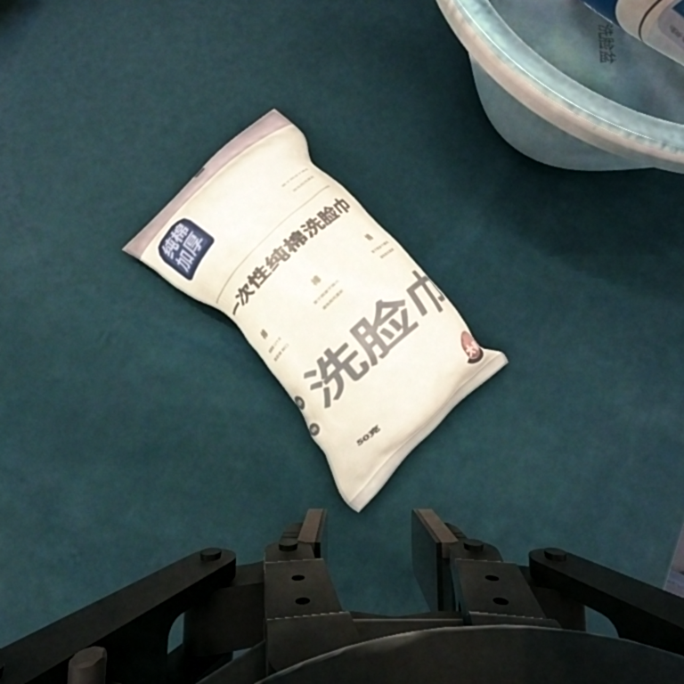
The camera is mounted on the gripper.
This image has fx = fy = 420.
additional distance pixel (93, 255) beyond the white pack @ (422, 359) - 5 cm
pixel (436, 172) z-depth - 25 cm
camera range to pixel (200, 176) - 24 cm
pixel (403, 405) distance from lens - 19 cm
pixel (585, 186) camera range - 25 cm
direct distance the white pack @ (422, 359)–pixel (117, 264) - 18 cm
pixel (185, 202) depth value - 23 cm
